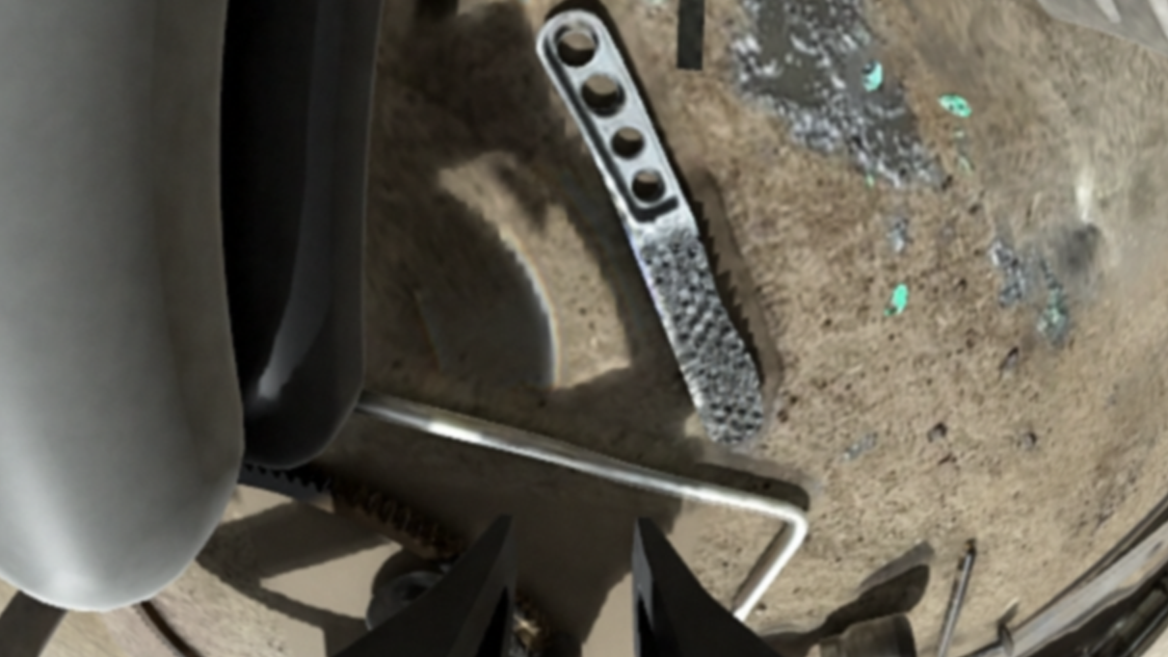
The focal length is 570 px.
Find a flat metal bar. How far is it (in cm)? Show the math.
Pixel: (680, 267)
Opposite edges: (628, 237), (689, 210)
Apparent span = √((689 - 628)² + (237 - 210)²) = 67 px
Actual span ≈ 2.9 cm
Depth = focal length · actual span / apparent span = 570 · 2.9 / 67 = 24.7 cm
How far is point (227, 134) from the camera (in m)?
0.11
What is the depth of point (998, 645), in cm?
38.9
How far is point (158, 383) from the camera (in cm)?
8.6
